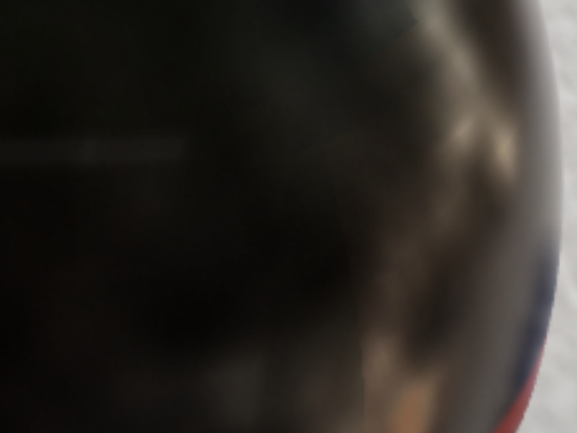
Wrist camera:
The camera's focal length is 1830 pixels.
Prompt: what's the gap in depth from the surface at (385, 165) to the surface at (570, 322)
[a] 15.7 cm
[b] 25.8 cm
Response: b

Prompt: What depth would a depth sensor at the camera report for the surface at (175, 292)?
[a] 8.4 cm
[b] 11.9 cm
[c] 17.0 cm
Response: a

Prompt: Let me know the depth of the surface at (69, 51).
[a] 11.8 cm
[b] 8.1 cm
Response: b

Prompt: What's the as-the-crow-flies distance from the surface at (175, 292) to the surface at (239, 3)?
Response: 1.4 cm

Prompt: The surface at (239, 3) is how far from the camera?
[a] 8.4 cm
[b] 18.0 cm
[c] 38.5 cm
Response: a

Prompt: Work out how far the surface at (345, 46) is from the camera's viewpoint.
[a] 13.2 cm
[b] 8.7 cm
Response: b

